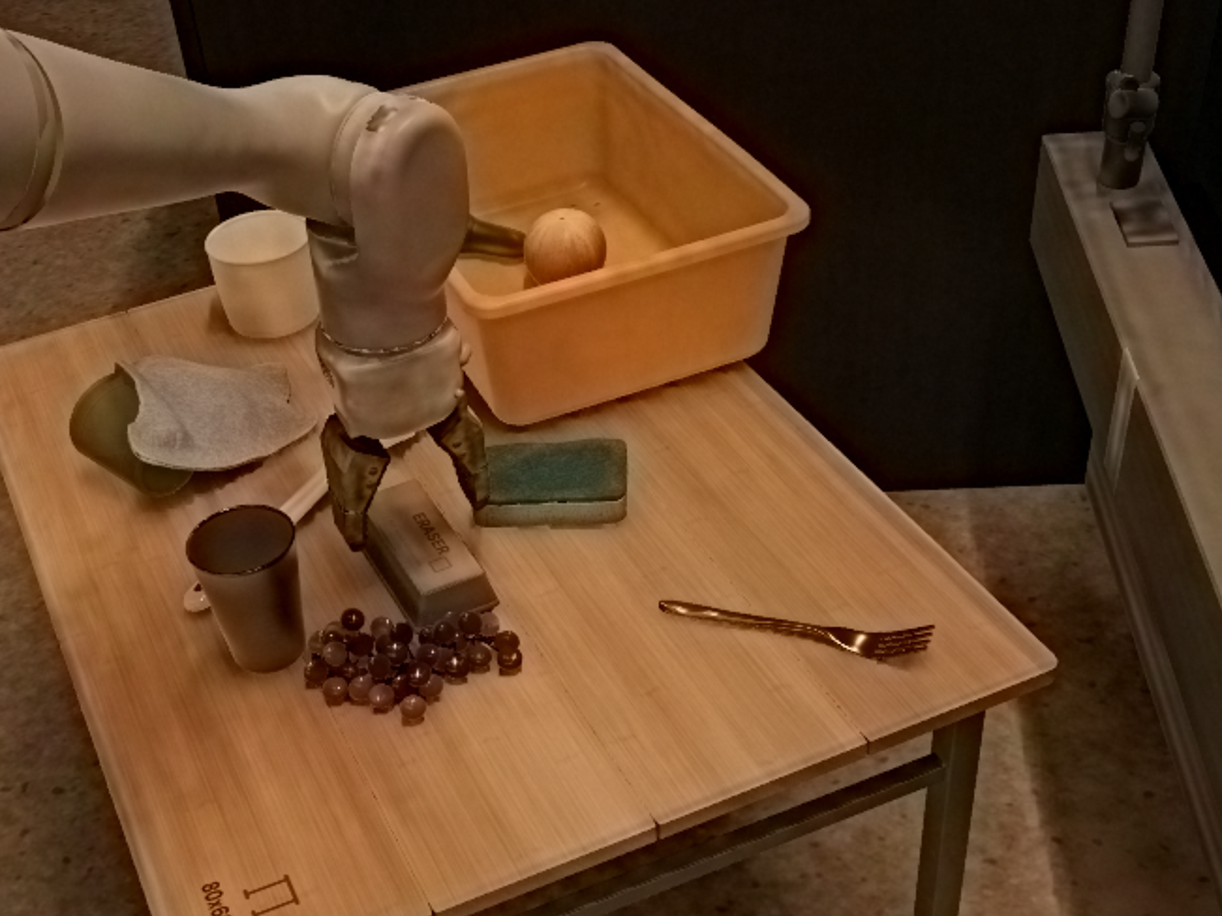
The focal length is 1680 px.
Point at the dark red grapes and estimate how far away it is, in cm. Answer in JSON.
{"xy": [404, 648], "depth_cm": 111.8}
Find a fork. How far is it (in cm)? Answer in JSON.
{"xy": [838, 635], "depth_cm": 111.3}
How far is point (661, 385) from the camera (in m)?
1.364
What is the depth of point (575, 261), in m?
1.438
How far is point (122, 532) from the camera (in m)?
1.292
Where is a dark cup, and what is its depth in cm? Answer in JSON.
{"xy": [248, 610], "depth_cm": 110.2}
